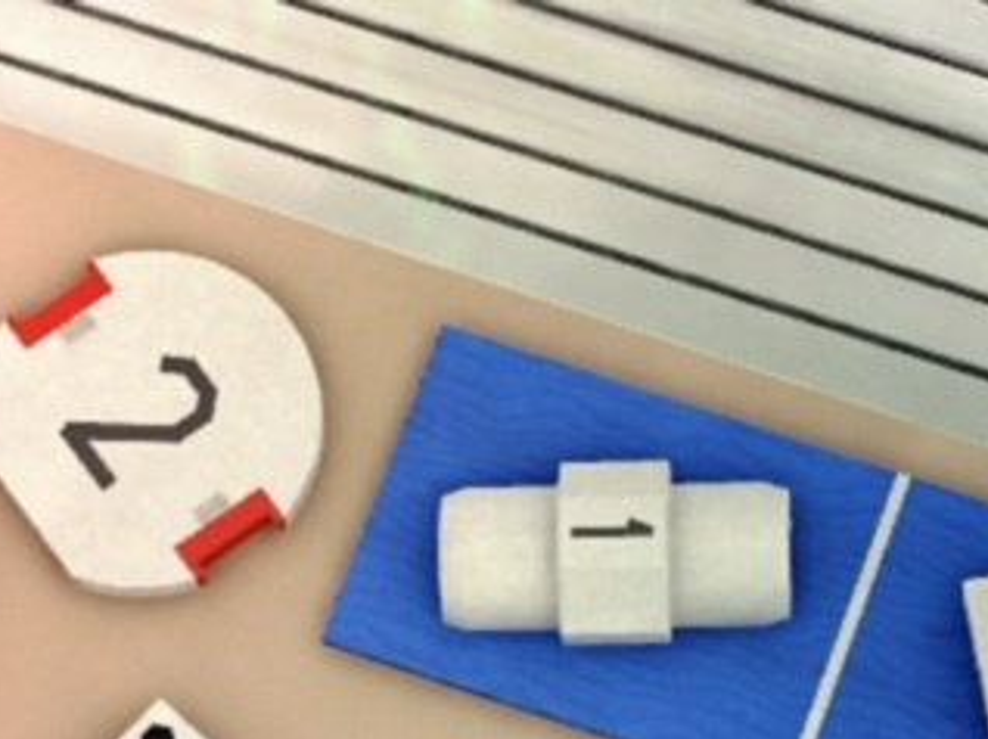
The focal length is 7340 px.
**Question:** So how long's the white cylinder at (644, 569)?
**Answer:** Estimated 13 cm.

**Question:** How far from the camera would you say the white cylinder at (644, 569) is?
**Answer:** 268 cm.

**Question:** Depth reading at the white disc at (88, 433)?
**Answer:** It's about 273 cm away.

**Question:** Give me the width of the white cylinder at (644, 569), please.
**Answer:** 7 cm wide.

